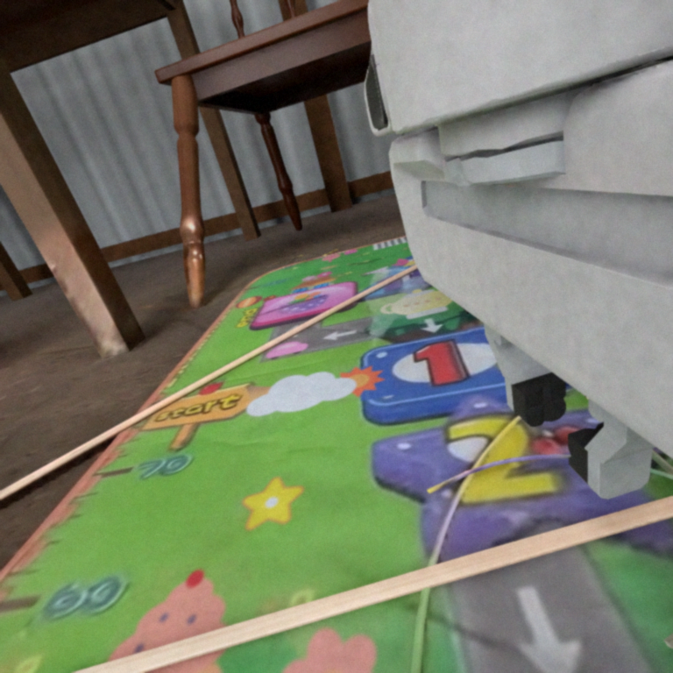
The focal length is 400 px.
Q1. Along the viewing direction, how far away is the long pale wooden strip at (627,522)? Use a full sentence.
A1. The z-distance from the camera to the long pale wooden strip at (627,522) is 17.4 cm.

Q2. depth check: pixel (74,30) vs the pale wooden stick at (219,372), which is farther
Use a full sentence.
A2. Seen from the camera, of pixel (74,30) and the pale wooden stick at (219,372) the further one is pixel (74,30).

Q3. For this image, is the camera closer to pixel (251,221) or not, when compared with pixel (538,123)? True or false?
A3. false

